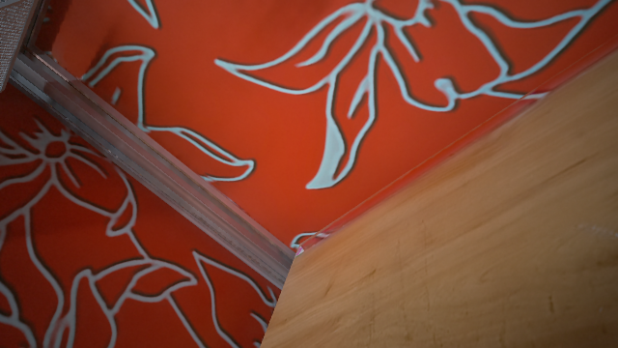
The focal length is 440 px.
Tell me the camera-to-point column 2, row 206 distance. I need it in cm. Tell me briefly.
The depth is 40.0 centimeters.
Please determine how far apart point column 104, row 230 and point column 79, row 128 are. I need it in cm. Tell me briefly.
Somewhere around 12.2 centimeters.
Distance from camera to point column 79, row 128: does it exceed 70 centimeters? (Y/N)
N
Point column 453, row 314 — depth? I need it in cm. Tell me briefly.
The camera is 25.5 centimeters from point column 453, row 314.
